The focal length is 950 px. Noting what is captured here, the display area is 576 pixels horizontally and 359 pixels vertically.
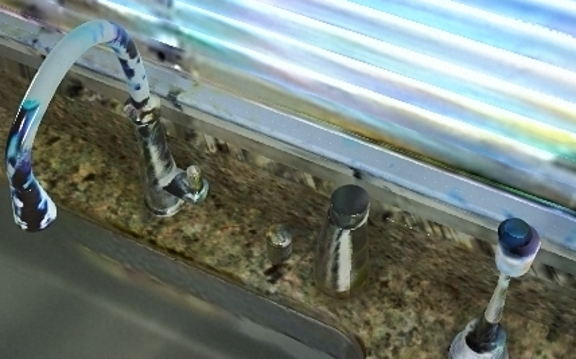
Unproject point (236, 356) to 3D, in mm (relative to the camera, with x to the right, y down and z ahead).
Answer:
(-80, 273, 1452)

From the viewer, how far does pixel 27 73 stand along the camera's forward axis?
4.454 ft

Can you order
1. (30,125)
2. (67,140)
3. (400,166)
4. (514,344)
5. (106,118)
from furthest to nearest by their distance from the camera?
(67,140) > (106,118) > (514,344) > (400,166) > (30,125)

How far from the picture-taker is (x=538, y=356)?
1198 millimetres

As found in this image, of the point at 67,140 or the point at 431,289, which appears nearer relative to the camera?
the point at 431,289

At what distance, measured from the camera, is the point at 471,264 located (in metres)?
1.189

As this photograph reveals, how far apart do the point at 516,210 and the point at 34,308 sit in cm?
82.0

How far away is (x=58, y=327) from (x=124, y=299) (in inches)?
4.54

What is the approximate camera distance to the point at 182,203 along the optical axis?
1342mm

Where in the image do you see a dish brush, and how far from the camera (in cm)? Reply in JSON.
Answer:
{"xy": [466, 347], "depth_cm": 114.3}

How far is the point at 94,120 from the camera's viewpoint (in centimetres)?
135.5

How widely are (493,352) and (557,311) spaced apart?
0.114 m

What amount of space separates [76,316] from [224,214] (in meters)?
0.352

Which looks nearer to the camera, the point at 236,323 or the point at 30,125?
the point at 30,125

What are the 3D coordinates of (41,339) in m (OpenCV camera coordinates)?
(-0.392, 0.254, 1.495)

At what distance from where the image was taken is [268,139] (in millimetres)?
1200

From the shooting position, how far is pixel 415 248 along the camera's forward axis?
1.221 meters

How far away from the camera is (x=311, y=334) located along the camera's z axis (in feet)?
4.260
